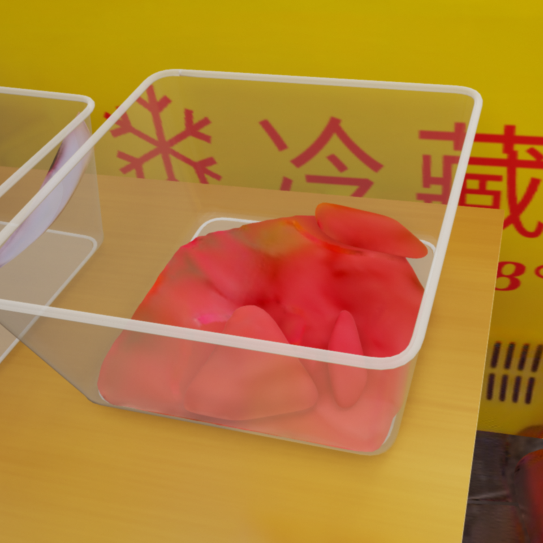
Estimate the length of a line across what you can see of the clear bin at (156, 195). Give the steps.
Actual size: about 33.0 cm
Edge pixels: (32, 198), (439, 275)
Apparent size = sqrt((439 - 32)^2 + (275 - 198)^2) = 414 px
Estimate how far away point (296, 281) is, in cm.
59.0
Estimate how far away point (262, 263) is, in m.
0.61
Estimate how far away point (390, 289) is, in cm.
57.5
